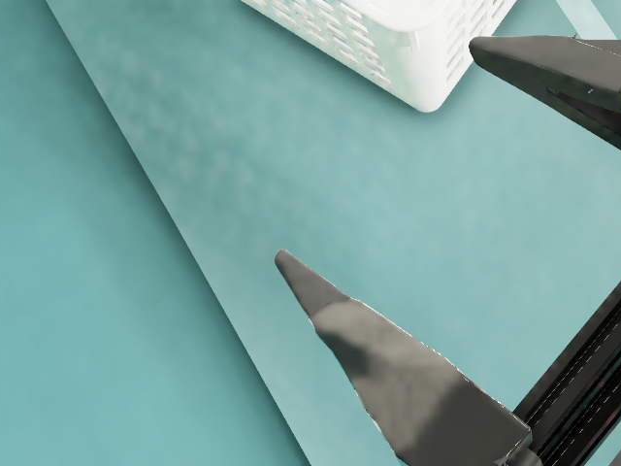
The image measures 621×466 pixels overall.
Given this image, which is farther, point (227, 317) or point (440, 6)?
point (227, 317)

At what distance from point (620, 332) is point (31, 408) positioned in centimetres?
38.2

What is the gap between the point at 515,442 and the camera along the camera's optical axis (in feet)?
1.51

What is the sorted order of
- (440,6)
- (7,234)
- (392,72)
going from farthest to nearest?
(7,234) > (392,72) > (440,6)

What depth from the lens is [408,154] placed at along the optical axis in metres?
0.82

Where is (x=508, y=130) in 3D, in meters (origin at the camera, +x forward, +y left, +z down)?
(0.813, -0.080, -0.041)

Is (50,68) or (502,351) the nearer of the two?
(502,351)

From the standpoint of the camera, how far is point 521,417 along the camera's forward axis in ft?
1.55

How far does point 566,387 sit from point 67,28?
42.9 centimetres

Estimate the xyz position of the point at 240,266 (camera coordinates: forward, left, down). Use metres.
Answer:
(0.810, 0.028, 0.013)

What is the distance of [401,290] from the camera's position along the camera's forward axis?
79.9 centimetres

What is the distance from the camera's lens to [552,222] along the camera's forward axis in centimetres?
79.9

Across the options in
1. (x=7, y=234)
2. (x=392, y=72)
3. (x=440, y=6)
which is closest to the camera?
(x=440, y=6)

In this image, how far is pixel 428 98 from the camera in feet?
2.61

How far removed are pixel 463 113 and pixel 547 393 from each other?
35.2cm

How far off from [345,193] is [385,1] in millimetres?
83

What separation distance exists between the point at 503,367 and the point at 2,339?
20.2 centimetres

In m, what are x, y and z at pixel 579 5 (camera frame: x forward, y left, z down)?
(0.825, -0.110, -0.093)

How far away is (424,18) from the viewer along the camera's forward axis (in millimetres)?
697

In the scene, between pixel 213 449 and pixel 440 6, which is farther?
pixel 213 449

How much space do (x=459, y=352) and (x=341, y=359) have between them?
0.30 m

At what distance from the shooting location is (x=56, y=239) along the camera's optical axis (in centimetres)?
82.7

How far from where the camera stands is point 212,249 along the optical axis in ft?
2.67
